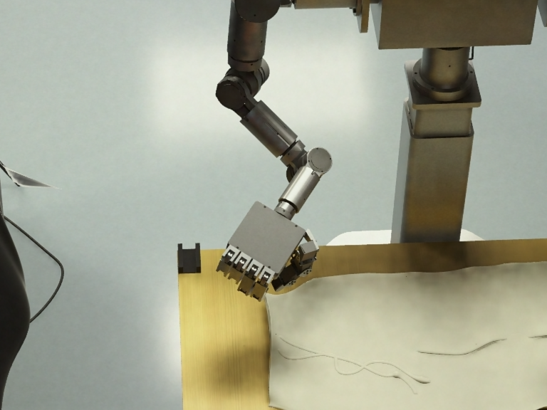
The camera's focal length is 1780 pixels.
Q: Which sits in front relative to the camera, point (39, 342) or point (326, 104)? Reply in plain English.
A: Comparing how far point (39, 342) and point (326, 104) are from the camera, the nearer is point (39, 342).
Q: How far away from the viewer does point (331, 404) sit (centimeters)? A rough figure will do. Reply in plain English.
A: Point (331, 404) appears at a camera distance of 375 centimeters.
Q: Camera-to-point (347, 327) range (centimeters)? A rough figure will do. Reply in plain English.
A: The estimated depth of point (347, 327) from the camera is 391 centimeters.
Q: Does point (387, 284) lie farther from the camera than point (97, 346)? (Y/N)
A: N
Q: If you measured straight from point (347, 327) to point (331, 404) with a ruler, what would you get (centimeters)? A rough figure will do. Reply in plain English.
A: Going straight from point (347, 327) to point (331, 404) covers 22 centimeters.
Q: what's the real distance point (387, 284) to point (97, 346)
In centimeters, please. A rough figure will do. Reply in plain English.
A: Measured point to point, point (387, 284) and point (97, 346) are 115 centimeters apart.
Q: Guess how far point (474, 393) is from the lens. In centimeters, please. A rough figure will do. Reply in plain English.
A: The distance from the camera to point (474, 393) is 378 centimeters.
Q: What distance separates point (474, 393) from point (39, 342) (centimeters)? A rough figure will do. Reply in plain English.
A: As the crow flies, point (474, 393) to point (39, 342) is 152 centimeters.
